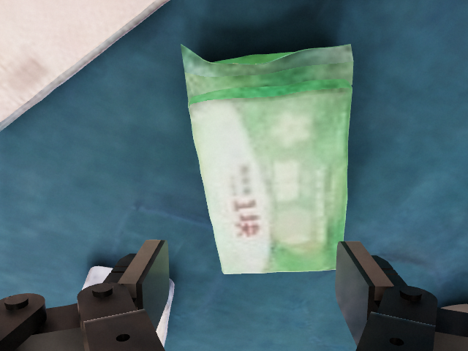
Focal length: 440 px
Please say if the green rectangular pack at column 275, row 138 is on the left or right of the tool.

right

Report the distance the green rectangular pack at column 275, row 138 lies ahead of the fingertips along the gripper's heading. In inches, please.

1.8 inches

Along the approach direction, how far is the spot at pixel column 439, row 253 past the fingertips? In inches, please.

5.3 inches

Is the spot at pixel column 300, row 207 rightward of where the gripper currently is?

yep

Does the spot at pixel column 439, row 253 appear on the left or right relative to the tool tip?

right

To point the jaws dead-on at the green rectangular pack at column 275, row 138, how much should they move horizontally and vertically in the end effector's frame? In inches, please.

0.4 inches right, then 1.5 inches up

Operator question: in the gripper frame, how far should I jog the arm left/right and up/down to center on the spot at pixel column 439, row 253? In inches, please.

4.9 inches right, then 1.8 inches down

